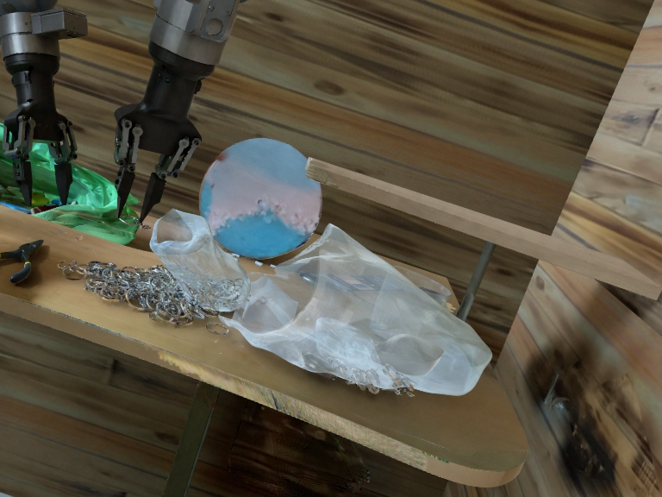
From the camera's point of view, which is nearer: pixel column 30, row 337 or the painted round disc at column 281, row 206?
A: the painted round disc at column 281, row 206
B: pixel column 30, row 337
A
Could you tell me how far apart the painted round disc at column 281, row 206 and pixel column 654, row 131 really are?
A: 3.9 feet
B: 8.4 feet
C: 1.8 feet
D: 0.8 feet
C
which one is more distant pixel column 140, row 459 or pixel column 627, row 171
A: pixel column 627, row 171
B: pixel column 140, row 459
B
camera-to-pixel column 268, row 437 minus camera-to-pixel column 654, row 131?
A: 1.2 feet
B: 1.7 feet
A
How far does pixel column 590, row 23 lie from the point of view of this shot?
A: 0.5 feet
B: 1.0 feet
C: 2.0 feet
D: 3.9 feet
D
